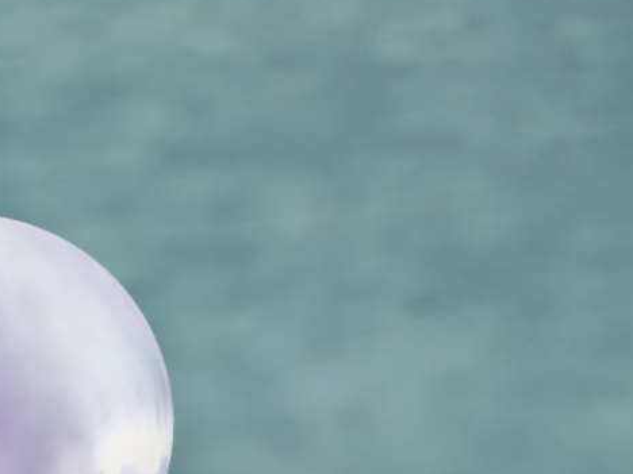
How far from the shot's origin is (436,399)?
41.1 centimetres

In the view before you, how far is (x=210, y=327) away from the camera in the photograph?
1.382 ft

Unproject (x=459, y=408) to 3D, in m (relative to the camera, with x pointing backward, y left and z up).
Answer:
(-0.409, -0.024, -0.029)

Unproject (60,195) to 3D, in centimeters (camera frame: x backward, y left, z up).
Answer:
(-44.5, 4.6, 0.8)

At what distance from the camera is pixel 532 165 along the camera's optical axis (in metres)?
0.457

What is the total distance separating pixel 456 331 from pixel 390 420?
0.025m

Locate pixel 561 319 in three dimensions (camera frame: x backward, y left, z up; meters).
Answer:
(-0.426, -0.043, -0.014)

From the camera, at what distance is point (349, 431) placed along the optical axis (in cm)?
40.4

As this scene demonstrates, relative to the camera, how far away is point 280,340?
1.376 feet

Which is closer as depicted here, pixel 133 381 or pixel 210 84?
pixel 133 381

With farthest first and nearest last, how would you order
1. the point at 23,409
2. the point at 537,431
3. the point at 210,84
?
1. the point at 210,84
2. the point at 537,431
3. the point at 23,409

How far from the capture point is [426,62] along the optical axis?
47.8 centimetres

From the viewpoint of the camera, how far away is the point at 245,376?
413 millimetres

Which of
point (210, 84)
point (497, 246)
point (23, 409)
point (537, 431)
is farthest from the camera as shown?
point (210, 84)

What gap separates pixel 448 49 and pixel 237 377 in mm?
100

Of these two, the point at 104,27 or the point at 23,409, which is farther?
the point at 104,27

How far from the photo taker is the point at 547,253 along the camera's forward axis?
439 millimetres

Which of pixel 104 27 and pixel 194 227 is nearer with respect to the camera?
pixel 194 227

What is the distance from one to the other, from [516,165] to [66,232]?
3.33 inches

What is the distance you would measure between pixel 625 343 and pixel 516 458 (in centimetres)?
3.4

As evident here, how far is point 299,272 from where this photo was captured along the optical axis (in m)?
0.432

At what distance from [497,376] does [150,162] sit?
3.18 inches

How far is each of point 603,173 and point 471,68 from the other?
3.8 cm
